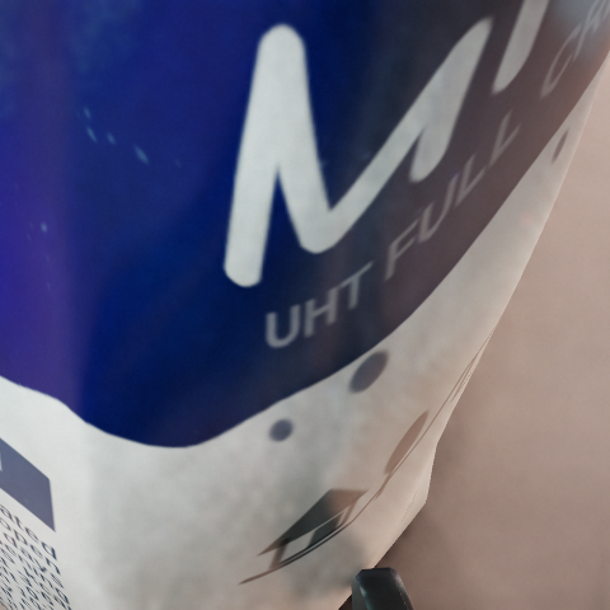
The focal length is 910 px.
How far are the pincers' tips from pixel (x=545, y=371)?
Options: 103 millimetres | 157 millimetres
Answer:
103 millimetres
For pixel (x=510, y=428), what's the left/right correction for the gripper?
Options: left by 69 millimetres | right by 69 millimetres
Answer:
right by 69 millimetres
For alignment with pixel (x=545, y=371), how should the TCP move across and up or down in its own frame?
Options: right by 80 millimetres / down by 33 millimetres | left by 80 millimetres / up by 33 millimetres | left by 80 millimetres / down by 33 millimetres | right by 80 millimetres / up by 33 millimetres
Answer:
right by 80 millimetres / up by 33 millimetres
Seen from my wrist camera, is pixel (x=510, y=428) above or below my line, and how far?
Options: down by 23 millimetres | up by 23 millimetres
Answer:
up by 23 millimetres
